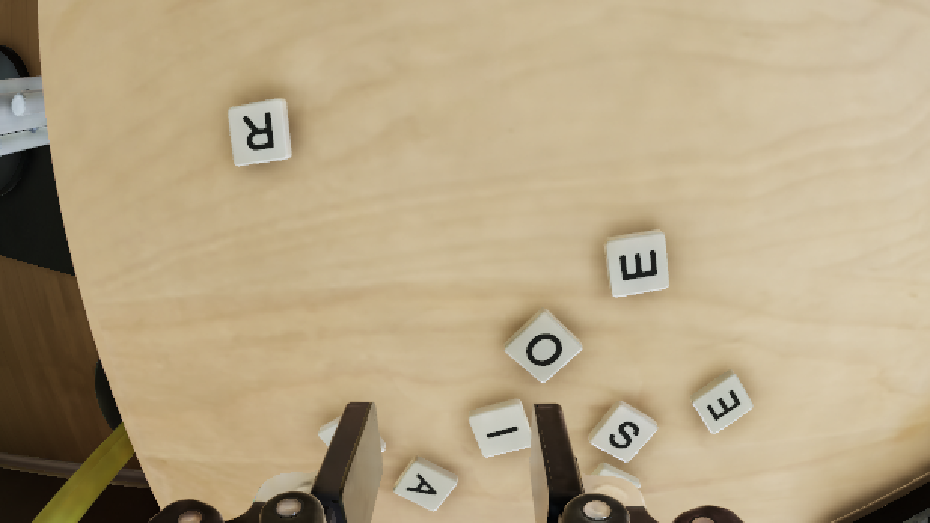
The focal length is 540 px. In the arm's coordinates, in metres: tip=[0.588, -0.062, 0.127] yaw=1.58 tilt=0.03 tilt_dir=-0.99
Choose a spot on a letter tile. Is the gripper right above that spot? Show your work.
Letter tile: pixel (430, 492)
Going straight down, the gripper lands at: (464, 351)
Offset right in the image ≈ -0.015 m
Offset up in the image ≈ -0.056 m
Image right, in the arm's axes = (cos(yaw), sin(yaw)) = (cos(1.58), sin(1.58)) = (-0.009, 1.000)
Image up, in the arm's axes = (-sin(yaw), cos(yaw)) = (-1.000, -0.009)
Move = offset right * image right + offset up * image up = -0.015 * (-0.009, 1.000) + (-0.056) * (-1.000, -0.009) = (0.056, -0.014) m
New position = tip + move = (0.588, -0.062) + (0.056, -0.014) = (0.644, -0.076) m
Length of the move = sqrt(0.056^2 + (-0.014)^2) = 0.058 m
Lined up (within 0.02 m)? 0.058 >= 0.02, so no
